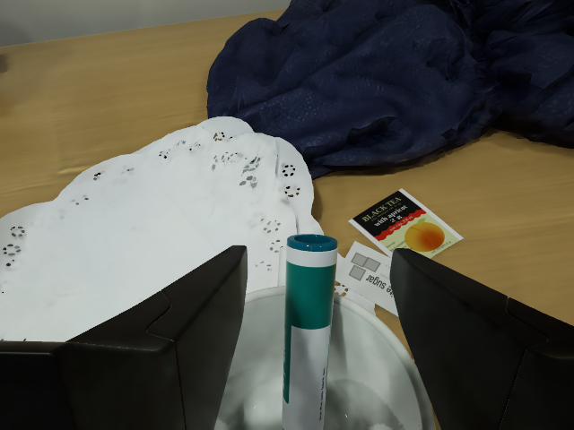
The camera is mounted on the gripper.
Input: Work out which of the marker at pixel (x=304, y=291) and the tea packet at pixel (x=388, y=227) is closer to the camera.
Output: the marker
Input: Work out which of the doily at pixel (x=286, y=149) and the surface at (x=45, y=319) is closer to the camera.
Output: the surface at (x=45, y=319)
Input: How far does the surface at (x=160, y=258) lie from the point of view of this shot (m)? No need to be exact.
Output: 0.27 meters
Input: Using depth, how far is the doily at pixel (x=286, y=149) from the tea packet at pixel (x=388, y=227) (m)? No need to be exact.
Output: 0.10 meters
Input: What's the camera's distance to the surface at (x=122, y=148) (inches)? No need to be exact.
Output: 15 inches
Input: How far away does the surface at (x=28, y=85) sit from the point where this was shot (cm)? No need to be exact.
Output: 50 centimeters
